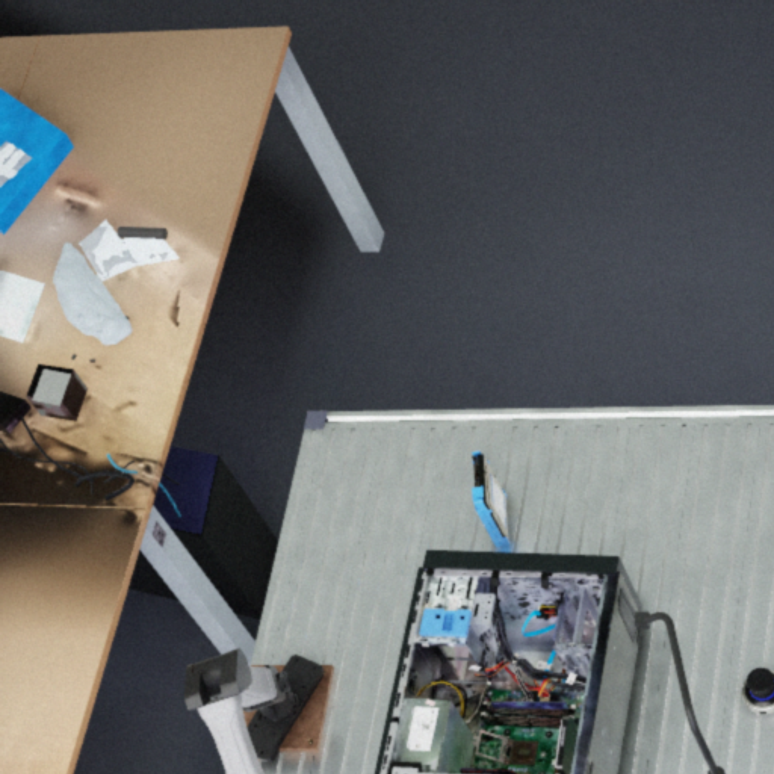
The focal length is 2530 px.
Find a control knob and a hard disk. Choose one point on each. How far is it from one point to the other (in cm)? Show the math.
Control knob: at (770, 699), depth ≈ 421.9 cm
Hard disk: at (496, 498), depth ≈ 451.0 cm
Offset in the image plane ≈ 56.4 cm
Depth offset = 451.0 - 421.9 = 29.1 cm
Straight-line distance = √(offset in the image plane² + depth offset²) = √(56.4² + 29.1²) = 63.5 cm
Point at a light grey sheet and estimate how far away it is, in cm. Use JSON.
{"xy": [92, 298], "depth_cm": 512.0}
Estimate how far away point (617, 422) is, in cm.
462.4
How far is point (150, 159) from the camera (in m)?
5.33
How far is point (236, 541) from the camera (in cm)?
538.6
